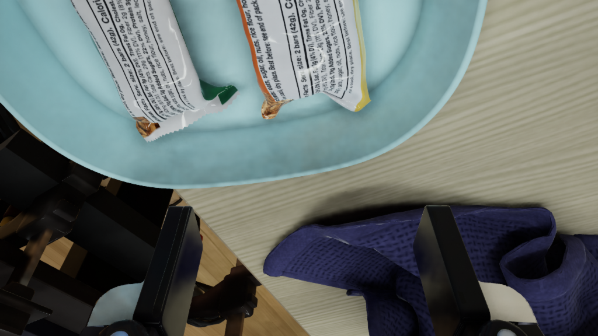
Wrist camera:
Who is nearer to the camera, point (374,283) or the white snack bar @ (125,46)? Format: JSON Answer: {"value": "white snack bar @ (125,46)"}
Depth reading at point (396,187)? Measure in inches. Format: JSON Answer: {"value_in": 9.1}
I'd like the distance from the camera to point (221,210). Measure in inches. Format: JSON Answer: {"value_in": 9.6}
Nearer to camera: point (61,38), or point (548,141)? Format: JSON Answer: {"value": "point (61,38)"}
